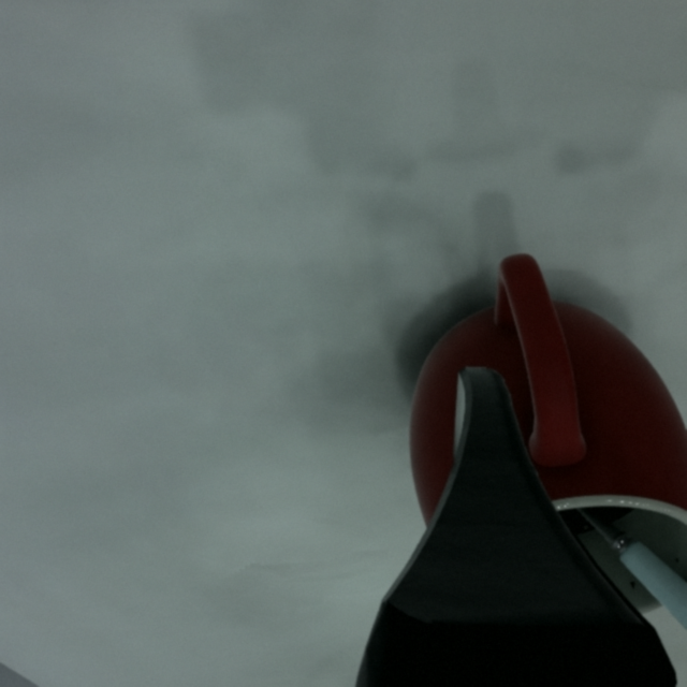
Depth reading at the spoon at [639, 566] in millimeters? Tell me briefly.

I'd say 185 mm.

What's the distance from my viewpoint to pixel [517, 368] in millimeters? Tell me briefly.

About 185 mm.

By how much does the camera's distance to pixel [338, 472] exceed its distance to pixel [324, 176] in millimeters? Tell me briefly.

I'd say 102 mm.

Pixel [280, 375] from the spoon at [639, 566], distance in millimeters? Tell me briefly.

Around 143 mm.

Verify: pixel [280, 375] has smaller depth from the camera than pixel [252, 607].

Yep

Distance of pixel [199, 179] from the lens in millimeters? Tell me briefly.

Approximately 195 mm.

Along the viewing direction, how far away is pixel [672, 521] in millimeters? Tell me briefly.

It's about 195 mm away.

